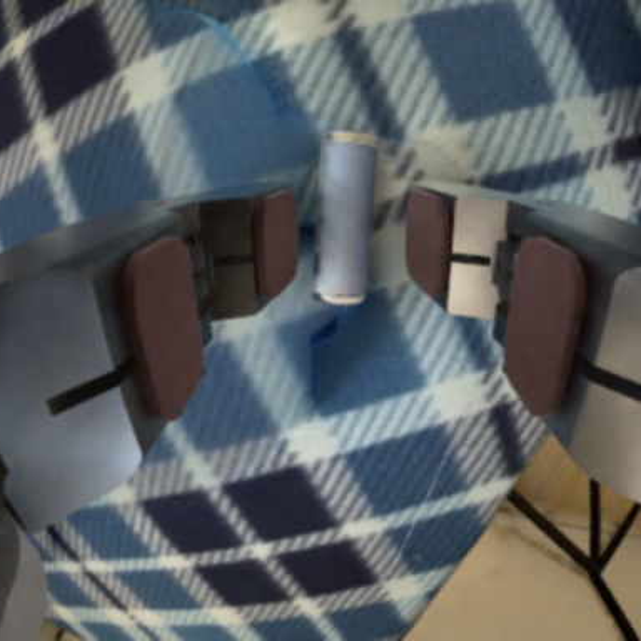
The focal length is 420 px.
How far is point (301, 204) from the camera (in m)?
0.162
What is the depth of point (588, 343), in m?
0.056
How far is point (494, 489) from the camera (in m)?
0.209
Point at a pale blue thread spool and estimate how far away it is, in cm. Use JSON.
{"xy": [339, 217], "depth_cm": 14.5}
